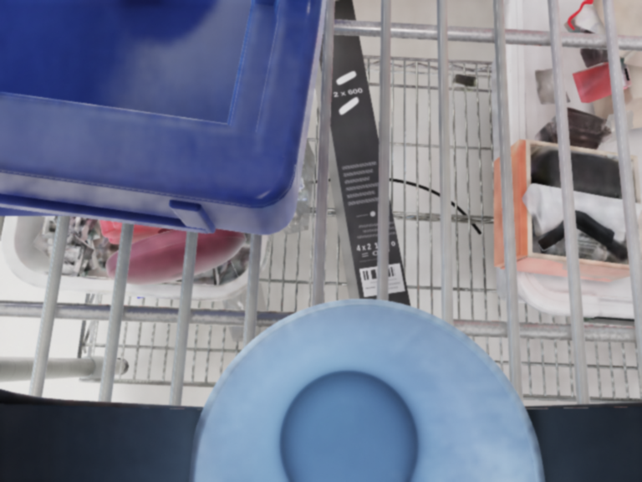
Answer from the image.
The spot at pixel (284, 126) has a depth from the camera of 7.9 cm.
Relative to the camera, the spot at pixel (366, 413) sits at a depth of 13.2 cm.
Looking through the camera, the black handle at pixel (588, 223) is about 52.4 cm away.
